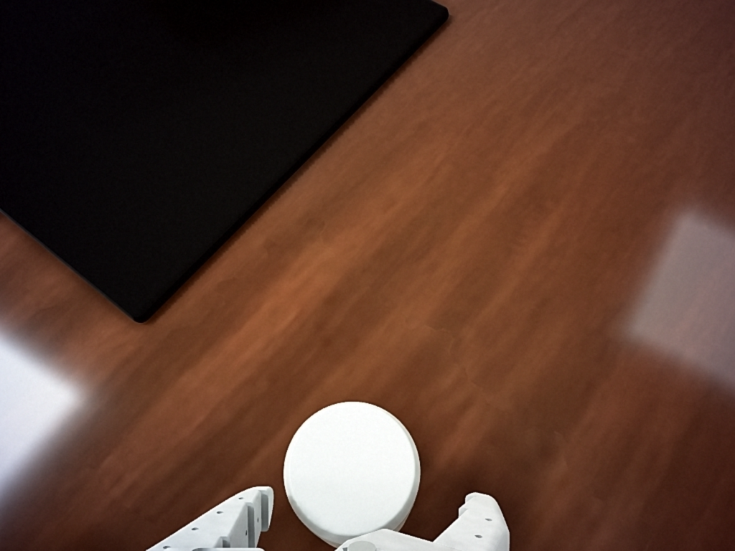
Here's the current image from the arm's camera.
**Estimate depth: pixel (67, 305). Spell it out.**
twenty-seven centimetres

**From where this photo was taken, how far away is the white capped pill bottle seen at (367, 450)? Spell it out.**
eighteen centimetres

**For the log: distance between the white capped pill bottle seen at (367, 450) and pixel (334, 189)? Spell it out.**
fifteen centimetres

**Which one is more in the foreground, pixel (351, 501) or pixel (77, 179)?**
pixel (351, 501)

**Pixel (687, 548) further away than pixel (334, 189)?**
no

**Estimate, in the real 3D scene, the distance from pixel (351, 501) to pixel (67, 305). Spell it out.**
seventeen centimetres

